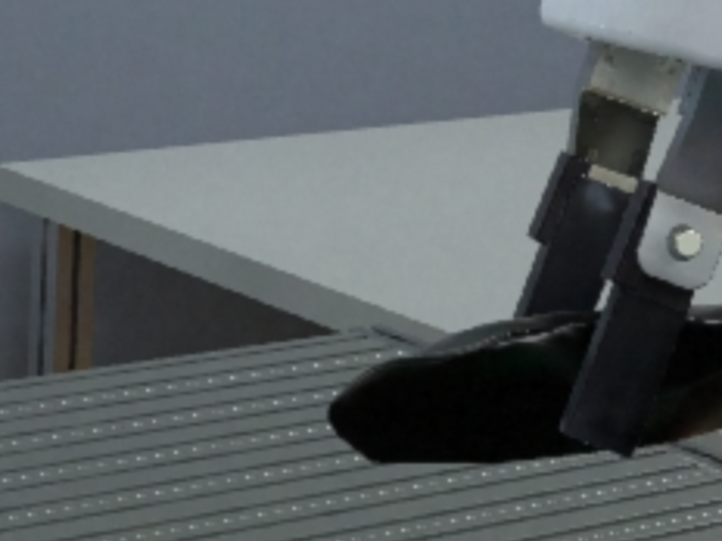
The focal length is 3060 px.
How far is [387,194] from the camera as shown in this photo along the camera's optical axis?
8.544 feet

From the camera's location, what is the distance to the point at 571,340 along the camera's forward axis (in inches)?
28.38

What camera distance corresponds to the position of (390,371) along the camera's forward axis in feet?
2.346

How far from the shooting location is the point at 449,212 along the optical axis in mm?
2548

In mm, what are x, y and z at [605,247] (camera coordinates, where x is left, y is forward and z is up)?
(-60, 759, 6)

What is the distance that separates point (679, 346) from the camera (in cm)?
71.0

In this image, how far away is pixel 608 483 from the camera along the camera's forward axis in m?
1.861

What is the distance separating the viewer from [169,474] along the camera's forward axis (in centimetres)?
181.2

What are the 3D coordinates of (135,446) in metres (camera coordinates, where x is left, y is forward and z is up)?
(0.137, 1.862, -0.107)

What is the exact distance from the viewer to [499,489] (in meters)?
1.822

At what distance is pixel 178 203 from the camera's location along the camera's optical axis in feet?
8.277
